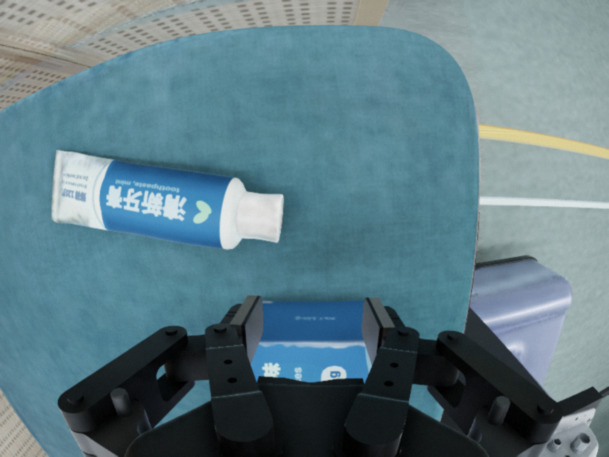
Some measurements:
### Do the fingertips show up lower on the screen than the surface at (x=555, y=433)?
no

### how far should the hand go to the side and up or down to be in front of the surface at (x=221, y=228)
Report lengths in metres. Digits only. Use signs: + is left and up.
[0.051, 0.042]

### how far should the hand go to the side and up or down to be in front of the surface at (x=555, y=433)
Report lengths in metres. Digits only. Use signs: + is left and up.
[-0.311, -0.222]

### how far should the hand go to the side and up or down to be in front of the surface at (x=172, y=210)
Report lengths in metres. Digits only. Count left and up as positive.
[0.083, 0.052]

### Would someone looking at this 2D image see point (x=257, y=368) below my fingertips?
yes

